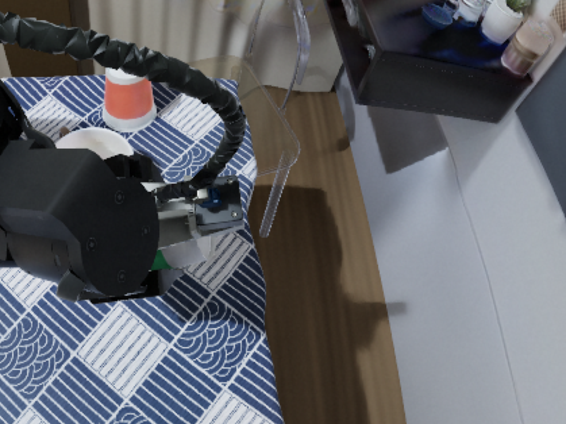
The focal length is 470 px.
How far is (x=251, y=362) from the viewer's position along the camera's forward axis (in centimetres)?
49.4

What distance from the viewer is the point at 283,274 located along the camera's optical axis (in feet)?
4.550

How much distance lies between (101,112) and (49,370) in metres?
0.358

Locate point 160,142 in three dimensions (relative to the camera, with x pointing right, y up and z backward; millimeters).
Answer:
(-163, 95, -613)

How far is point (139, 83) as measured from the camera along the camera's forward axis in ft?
1.823

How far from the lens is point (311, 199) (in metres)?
1.548

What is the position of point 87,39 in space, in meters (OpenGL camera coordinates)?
(-0.057, 0.052, -0.126)

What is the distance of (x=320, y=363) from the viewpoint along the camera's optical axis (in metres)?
1.274

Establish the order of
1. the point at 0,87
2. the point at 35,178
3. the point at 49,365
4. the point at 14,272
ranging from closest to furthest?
the point at 35,178
the point at 0,87
the point at 49,365
the point at 14,272

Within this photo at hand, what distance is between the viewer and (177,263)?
1.275 feet

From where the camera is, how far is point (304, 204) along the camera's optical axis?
153.1 cm

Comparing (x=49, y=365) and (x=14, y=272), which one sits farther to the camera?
(x=14, y=272)

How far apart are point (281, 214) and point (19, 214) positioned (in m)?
1.312

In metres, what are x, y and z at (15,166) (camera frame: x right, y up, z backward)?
(-0.129, 0.024, -0.203)

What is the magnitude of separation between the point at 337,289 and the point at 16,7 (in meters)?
1.261

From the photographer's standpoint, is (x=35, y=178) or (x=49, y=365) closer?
(x=35, y=178)

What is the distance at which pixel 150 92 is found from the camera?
59.2cm

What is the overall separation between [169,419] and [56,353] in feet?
0.467

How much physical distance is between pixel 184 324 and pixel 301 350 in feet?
2.764

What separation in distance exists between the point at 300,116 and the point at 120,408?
142.3 centimetres

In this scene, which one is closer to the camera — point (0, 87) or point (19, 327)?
point (0, 87)

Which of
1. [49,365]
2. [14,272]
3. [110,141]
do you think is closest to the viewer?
[49,365]

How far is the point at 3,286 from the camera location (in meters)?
0.468
